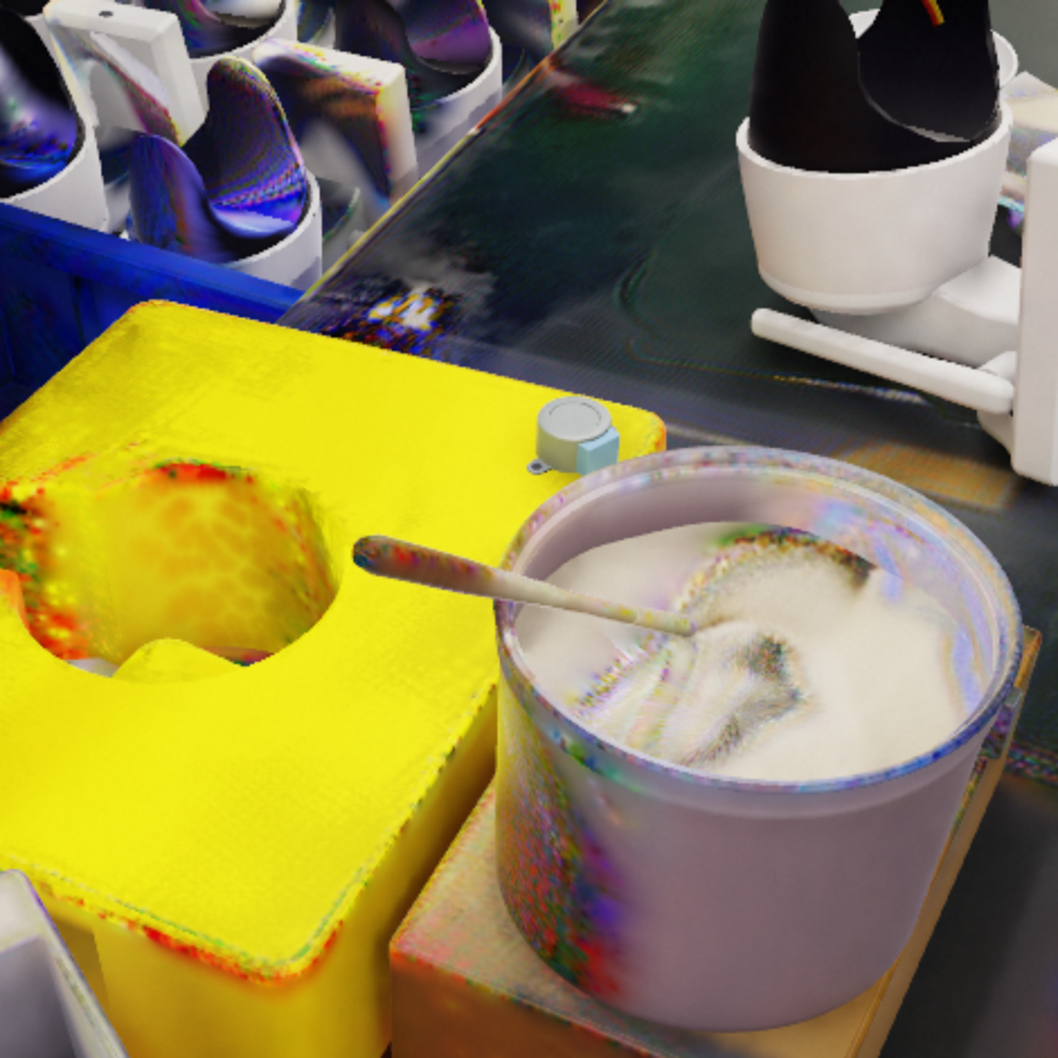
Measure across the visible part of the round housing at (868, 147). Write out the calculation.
Actual span ~ 10.9 cm
Endpoints: (736, 147), (1007, 147)
Span in the image = 1007 - 736 = 271 px
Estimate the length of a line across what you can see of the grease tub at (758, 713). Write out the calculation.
Actual span ~ 15.8 cm
Endpoints: (758, 445), (758, 1030)
Span in the image = 1030 - 445 = 585 px
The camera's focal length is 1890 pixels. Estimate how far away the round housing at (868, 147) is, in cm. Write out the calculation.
Depth = focal length * actual span / span in the image = 1890 * 10.9 / 271 = 76.0 cm
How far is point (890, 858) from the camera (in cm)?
45.9
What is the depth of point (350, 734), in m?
0.568
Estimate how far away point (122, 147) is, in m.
1.231
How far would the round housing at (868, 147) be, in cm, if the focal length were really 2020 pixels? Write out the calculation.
Depth = focal length * actual span / span in the image = 2020 * 10.9 / 271 = 81.2 cm
